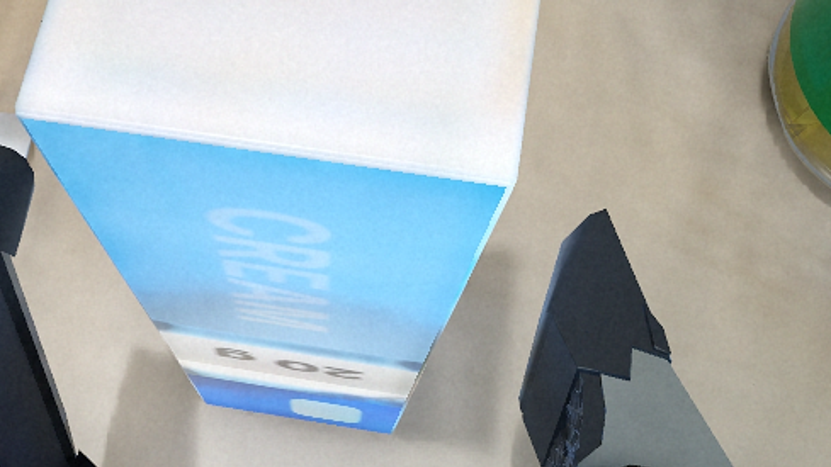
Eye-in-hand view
Prompt: what's the forward distance to the spot at pixel (784, 235) from the fingertips along the approach axis
Give it in m.
Response: Approximately 0.038 m.

Prompt: How far left or right should I steer the arm to line up with the spot at pixel (784, 235) in m?
Response: Right 0.102 m.

